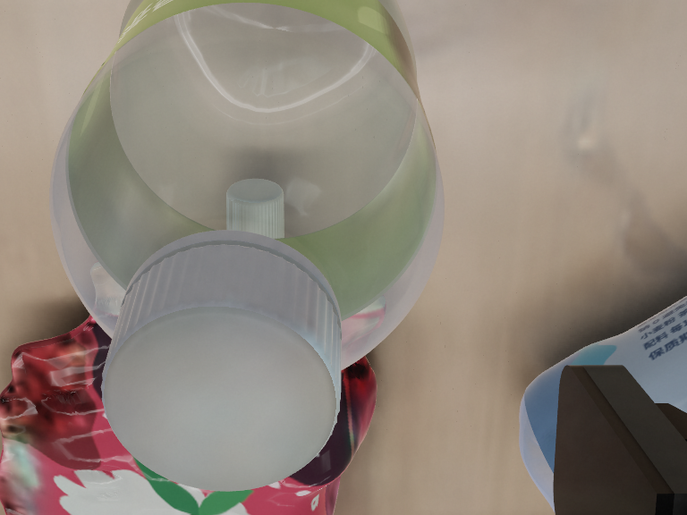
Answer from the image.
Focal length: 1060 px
What is the depth value of point (38,114)?
(A) 28.0 cm (B) 16.4 cm
Answer:
A
What depth does the camera see point (585,432) at?
(A) 19.0 cm (B) 46.1 cm (C) 29.6 cm (D) 12.2 cm
Answer:
D
Can you tell me which is farther away, point (538,325) or point (116,18)?
(A) point (538,325) (B) point (116,18)
Answer:
A
Estimate how far from the lens point (133,446) is.
(A) 21.7 cm (B) 13.5 cm
Answer:
B
please estimate depth for point (575,132)
(A) 28.5 cm (B) 19.3 cm
Answer:
A
